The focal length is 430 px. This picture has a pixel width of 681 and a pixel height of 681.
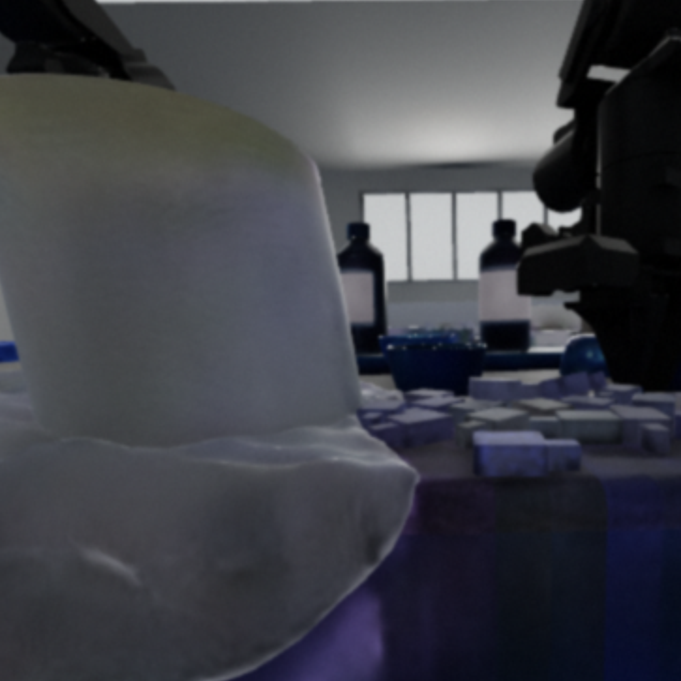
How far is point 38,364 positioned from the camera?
0.157 metres

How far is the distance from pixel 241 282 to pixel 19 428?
8.1cm

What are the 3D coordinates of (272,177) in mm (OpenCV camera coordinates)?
(-17, -54, 159)

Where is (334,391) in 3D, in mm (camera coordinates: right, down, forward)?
(3, 20, 168)

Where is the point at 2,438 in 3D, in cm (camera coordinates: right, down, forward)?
(-9.2, 3.0, 15.4)

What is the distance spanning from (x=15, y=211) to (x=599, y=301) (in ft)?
0.858

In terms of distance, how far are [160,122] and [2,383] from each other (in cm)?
13.4

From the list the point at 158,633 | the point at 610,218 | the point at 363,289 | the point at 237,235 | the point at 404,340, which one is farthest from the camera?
the point at 363,289

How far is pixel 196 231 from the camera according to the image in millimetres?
146

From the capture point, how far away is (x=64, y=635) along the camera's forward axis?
10.8 centimetres

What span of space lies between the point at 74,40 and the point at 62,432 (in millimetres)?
437

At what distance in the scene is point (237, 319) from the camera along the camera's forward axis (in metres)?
0.149

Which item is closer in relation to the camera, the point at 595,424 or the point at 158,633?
the point at 158,633

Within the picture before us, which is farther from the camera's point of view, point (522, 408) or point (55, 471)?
point (522, 408)

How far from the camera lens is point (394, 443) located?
15.4 cm

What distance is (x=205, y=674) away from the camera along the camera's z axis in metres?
0.104

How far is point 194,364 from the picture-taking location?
0.145 m

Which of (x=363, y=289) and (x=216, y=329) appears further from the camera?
(x=363, y=289)

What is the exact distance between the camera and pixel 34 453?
0.138 meters

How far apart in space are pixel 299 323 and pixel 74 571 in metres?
0.088

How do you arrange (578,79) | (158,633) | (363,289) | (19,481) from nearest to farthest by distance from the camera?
1. (158,633)
2. (19,481)
3. (578,79)
4. (363,289)

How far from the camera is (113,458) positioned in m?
0.128

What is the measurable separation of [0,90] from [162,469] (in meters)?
0.110
